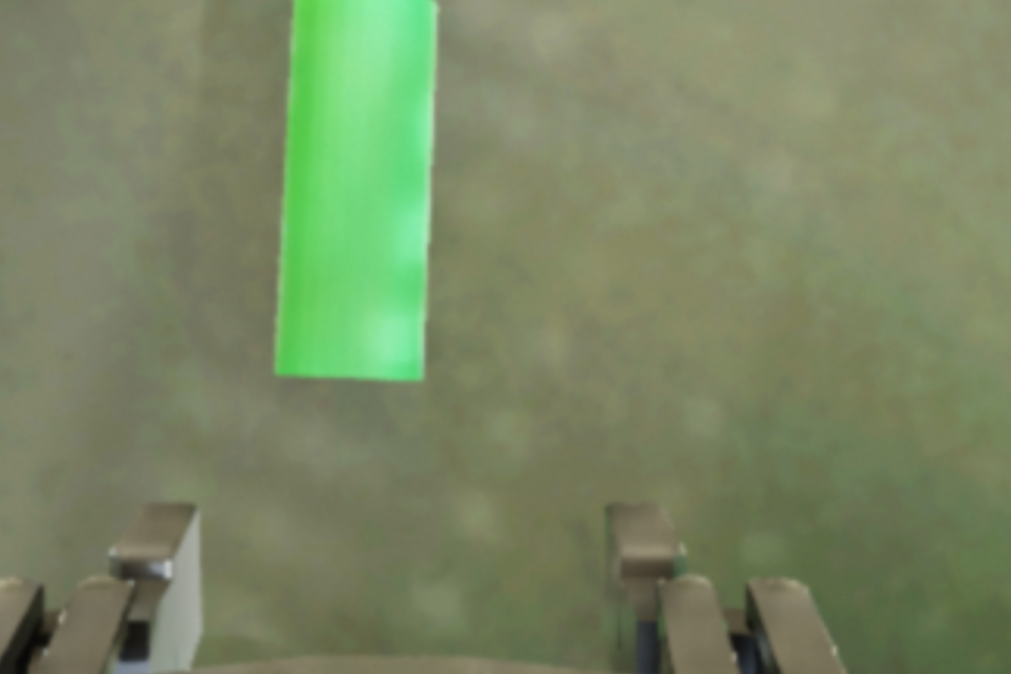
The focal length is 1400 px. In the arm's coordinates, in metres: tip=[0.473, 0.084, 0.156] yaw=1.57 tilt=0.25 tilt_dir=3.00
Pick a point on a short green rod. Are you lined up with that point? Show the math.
Short green rod: pixel (372, 322)
Going straight down, the gripper lands at: (399, 498)
Offset right in the image ≈ -0.006 m
Offset up in the image ≈ 0.037 m
Image right, in the arm's axes = (cos(yaw), sin(yaw)) = (cos(1.57), sin(1.57)) = (0.001, 1.000)
Image up, in the arm's axes = (-sin(yaw), cos(yaw)) = (-1.000, 0.001)
Move = offset right × image right + offset up × image up = -0.006 × (0.001, 1.000) + 0.037 × (-1.000, 0.001) = (-0.037, -0.006) m
Goal = tip + move = (0.473, 0.084) + (-0.037, -0.006) = (0.436, 0.078) m
Length of the move = √((-0.037)² + (-0.006)²) = 0.037 m
Lined up (within 0.02 m)? 0.037 ≥ 0.02, so no
